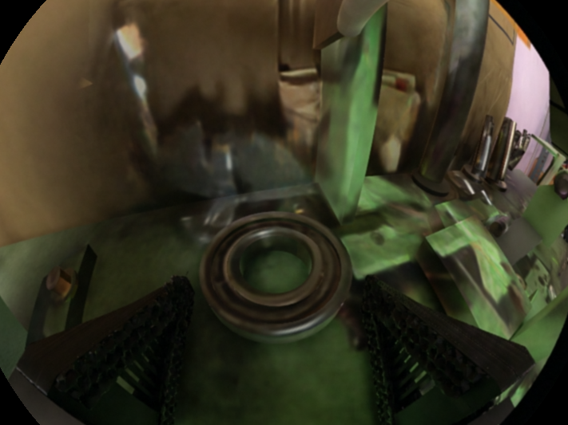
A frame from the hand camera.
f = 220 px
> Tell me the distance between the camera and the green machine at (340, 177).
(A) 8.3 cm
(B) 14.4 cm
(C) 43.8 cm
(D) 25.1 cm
B
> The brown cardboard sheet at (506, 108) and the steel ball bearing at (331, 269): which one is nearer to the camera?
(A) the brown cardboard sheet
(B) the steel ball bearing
B
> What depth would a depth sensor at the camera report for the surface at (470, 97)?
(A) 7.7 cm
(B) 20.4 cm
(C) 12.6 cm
C
